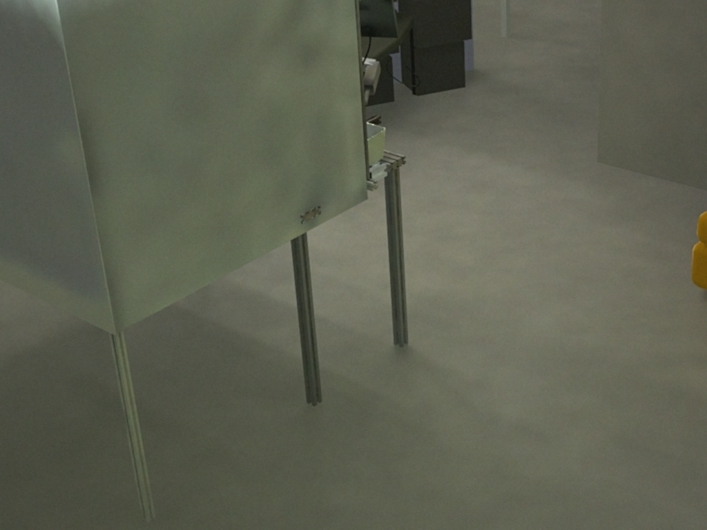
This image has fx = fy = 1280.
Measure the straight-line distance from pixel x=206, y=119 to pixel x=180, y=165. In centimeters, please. 15
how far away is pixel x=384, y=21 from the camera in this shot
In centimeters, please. 408
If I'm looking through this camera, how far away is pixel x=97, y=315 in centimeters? 363
